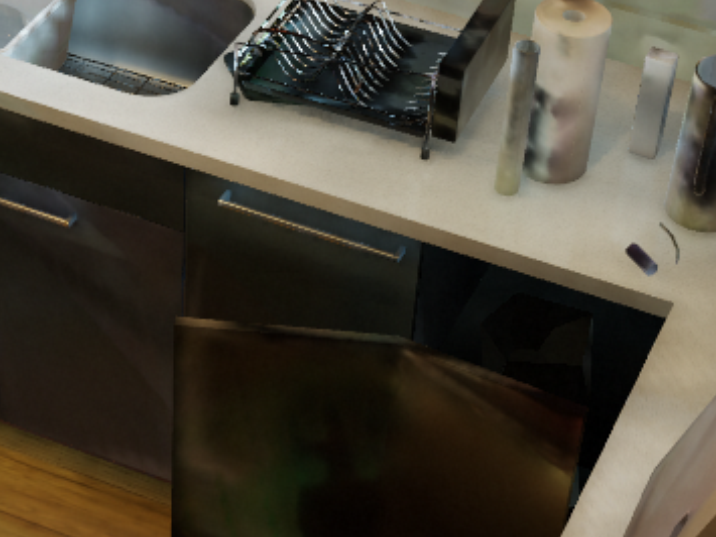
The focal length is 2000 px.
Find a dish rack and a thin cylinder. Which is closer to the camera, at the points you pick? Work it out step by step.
Dish rack: pixel (311, 71), depth ≈ 351.1 cm
Thin cylinder: pixel (519, 85), depth ≈ 318.6 cm
Depths: 318.6 < 351.1
Closer: thin cylinder
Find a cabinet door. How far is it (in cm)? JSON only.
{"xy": [79, 305], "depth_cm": 372.0}
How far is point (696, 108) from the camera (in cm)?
316.9
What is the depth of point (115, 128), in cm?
339.9
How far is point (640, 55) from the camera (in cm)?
364.4
